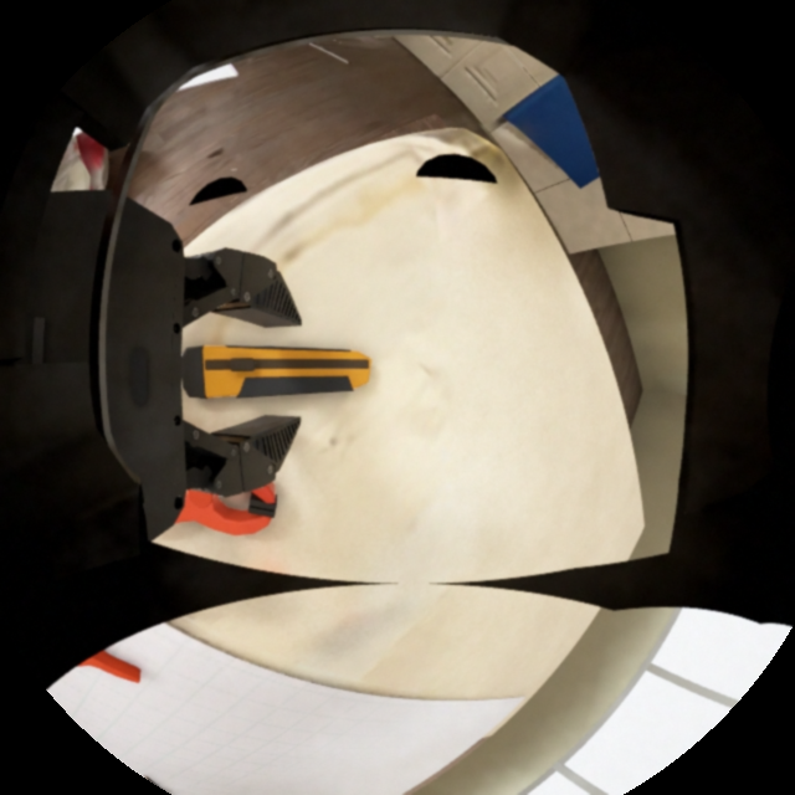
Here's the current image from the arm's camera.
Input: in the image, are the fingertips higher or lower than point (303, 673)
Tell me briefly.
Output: In the image, the fingertips appear higher than point (303, 673).
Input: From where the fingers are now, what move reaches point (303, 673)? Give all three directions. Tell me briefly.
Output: Roughly 30 mm left, 328 mm down and 12 mm forward.
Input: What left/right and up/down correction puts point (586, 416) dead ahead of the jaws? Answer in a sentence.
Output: Shift it 357 mm right and 67 mm down.
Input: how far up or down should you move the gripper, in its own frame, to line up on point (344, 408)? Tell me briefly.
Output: Around 30 mm down, I think.
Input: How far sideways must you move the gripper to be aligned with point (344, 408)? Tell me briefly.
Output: Estimate: 31 mm right.
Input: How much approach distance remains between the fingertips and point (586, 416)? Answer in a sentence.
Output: I'd say 252 mm.
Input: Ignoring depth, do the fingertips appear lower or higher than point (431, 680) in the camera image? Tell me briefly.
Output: In the camera image, the fingertips appear higher than point (431, 680).
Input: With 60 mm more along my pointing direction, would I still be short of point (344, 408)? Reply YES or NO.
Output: NO
